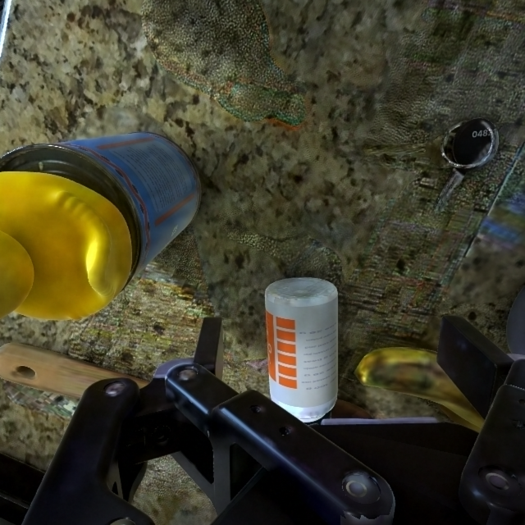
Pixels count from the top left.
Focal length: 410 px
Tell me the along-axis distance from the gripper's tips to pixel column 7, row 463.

about 153mm

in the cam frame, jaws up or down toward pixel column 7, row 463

down

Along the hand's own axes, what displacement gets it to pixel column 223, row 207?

51mm left, 28mm up and 126mm forward

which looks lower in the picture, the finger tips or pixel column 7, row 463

pixel column 7, row 463

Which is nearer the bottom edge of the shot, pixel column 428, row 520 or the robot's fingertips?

pixel column 428, row 520

